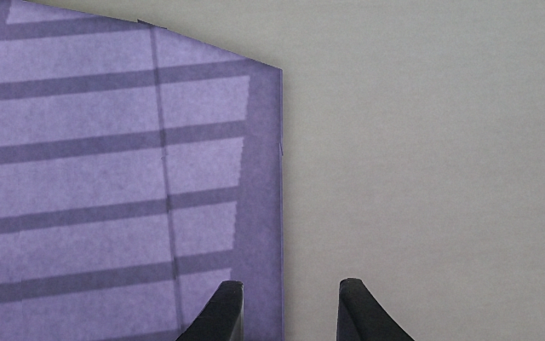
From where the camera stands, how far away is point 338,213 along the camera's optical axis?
0.19 m

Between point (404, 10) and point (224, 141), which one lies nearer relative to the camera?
point (224, 141)

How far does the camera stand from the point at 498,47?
0.21 meters

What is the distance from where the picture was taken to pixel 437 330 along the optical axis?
0.19 m

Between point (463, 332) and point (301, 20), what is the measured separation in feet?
0.51

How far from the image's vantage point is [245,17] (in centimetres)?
19.9

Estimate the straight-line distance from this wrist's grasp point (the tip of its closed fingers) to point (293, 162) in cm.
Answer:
8.0

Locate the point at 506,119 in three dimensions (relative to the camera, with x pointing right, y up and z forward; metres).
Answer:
(0.107, 0.023, 0.203)

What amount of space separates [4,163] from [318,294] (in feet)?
0.46

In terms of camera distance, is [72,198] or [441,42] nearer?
[72,198]

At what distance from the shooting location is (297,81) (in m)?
0.20

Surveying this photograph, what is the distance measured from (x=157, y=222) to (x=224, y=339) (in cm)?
9.6

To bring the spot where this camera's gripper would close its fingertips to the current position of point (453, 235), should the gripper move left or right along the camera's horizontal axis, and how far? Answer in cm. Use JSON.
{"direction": "right", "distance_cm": 7.4}

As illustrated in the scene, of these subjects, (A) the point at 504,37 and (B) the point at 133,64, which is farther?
(A) the point at 504,37

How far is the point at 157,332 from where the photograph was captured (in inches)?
6.83

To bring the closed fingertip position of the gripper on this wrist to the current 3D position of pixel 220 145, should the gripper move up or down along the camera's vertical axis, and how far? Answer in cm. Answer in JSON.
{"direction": "up", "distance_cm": 4.9}

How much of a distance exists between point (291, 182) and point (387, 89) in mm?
61

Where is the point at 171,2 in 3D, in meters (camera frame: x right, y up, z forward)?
(-0.045, 0.075, 0.197)

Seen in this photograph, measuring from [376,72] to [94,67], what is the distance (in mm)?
123

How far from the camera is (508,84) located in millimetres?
205

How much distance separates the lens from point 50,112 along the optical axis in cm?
18.1

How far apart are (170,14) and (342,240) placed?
12.5 centimetres

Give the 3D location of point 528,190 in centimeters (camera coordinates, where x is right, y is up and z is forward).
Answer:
(11.5, -0.9, 19.9)

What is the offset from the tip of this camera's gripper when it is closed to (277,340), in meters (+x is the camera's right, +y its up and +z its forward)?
(-0.003, -0.029, 0.052)

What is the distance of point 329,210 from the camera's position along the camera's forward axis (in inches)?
7.50
